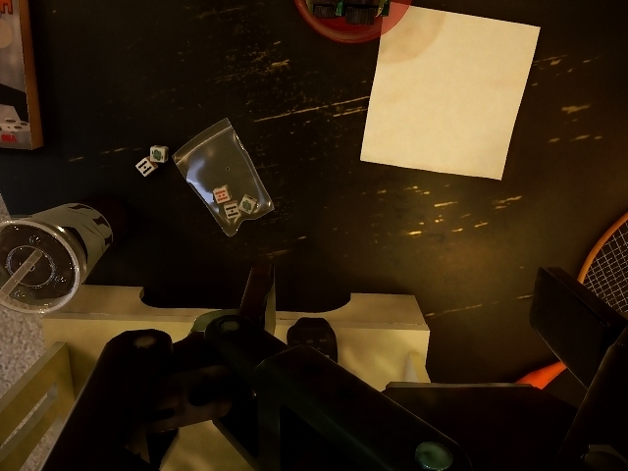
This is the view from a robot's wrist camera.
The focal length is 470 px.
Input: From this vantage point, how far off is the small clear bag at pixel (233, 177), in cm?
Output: 53.3 cm
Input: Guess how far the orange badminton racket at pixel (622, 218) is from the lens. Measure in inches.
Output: 22.1 in
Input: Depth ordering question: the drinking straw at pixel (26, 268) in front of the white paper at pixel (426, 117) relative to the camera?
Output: yes
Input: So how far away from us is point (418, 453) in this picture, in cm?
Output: 6.9 cm
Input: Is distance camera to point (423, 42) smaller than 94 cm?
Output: yes
